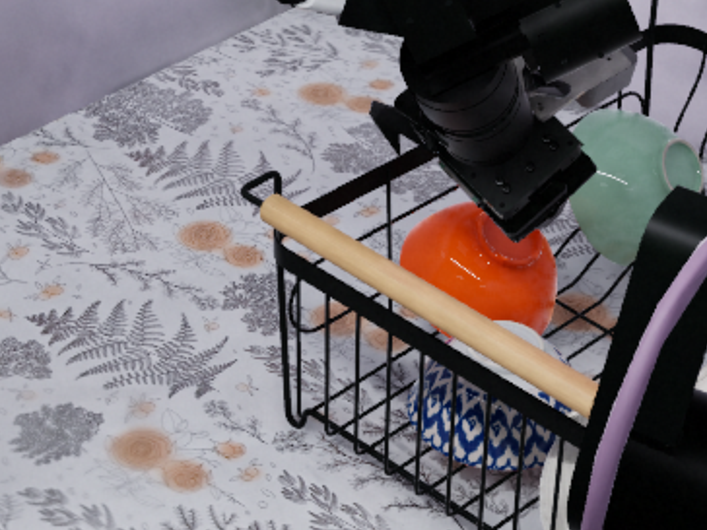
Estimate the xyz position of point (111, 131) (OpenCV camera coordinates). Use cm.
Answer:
(-20.2, -11.2, 151.4)

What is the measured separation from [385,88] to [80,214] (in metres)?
0.32

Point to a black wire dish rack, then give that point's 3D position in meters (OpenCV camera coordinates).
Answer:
(354, 263), at (0.001, -0.001, 1.020)

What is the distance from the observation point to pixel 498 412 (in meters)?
1.12

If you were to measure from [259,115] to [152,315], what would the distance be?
296 millimetres

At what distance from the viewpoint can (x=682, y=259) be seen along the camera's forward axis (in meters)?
0.54

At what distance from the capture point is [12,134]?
60.06 inches

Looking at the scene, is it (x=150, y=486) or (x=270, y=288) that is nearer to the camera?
(x=150, y=486)

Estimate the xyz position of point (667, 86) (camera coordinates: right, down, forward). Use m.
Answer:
(0.261, -0.149, 1.503)

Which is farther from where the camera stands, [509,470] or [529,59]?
[509,470]

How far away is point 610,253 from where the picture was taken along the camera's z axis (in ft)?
4.29

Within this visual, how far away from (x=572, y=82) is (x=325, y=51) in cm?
59.9

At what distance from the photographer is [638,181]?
128.3cm

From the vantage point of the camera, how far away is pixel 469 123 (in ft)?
3.28

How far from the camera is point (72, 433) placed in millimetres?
1194

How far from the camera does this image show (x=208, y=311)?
4.295ft

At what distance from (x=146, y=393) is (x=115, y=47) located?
0.45 metres

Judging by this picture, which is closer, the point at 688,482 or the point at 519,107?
the point at 688,482
